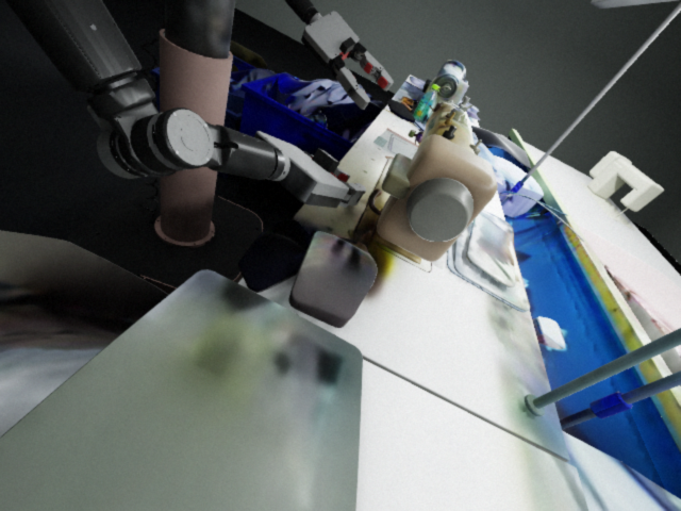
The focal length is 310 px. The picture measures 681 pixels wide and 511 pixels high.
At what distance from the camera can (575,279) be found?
104.9 cm

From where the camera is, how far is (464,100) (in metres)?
0.780

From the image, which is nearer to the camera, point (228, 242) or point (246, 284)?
point (246, 284)

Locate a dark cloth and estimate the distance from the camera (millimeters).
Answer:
[287, 256], 473 millimeters

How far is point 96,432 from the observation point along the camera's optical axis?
9.99 inches

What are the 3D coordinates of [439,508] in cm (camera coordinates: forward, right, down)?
(33.3, 10.8, 27.4)

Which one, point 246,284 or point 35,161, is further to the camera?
point 35,161

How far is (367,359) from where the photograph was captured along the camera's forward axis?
433 mm

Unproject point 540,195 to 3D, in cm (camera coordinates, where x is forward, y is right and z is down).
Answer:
(143.3, 93.1, -28.0)

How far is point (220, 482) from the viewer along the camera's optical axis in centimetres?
26.0

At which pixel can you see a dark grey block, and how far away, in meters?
(325, 298), 0.428 meters

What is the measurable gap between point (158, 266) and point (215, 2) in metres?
0.714

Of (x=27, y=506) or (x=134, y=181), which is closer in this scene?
(x=27, y=506)

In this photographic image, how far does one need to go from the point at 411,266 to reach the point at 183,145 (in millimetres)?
451

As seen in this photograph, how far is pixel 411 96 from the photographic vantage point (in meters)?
1.754

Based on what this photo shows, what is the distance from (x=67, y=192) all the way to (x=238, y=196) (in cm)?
73.3

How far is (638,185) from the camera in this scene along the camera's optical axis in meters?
1.639

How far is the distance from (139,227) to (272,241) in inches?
31.26

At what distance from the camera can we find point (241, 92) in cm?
177.9
